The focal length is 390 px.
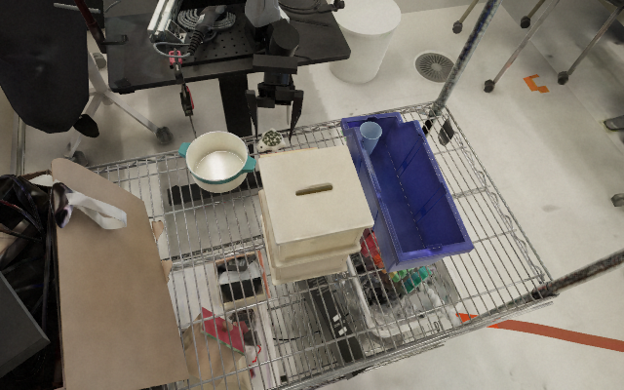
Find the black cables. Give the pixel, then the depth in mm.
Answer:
[44, 242], 539 mm

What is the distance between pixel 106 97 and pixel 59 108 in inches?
22.67

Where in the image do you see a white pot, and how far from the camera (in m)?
[214, 161], 0.860 m

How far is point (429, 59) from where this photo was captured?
213.7 cm

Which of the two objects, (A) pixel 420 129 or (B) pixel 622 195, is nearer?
(A) pixel 420 129

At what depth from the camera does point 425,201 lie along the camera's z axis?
782 mm

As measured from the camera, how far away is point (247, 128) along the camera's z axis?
1.268 meters

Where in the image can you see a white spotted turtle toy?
[271,138]

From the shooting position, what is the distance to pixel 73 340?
19.09 inches

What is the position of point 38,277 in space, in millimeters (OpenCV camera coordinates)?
(-390, 117, 551)

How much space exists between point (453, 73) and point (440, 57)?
1.403 metres

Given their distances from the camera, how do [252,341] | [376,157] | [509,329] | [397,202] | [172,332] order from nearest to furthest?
[172,332] < [397,202] < [376,157] < [252,341] < [509,329]

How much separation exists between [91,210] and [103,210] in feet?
0.084

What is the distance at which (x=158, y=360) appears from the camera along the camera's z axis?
1.959ft

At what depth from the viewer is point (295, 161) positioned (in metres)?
0.614

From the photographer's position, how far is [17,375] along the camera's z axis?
483 mm

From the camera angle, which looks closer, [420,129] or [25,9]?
[420,129]

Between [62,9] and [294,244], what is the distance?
4.185 ft

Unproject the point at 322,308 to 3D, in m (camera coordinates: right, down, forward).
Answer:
(0.031, 0.347, 1.182)

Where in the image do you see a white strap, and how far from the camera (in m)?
(61, 208), 0.543 m

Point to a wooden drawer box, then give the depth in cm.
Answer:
(300, 225), 56.0 cm

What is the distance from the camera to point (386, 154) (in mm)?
906
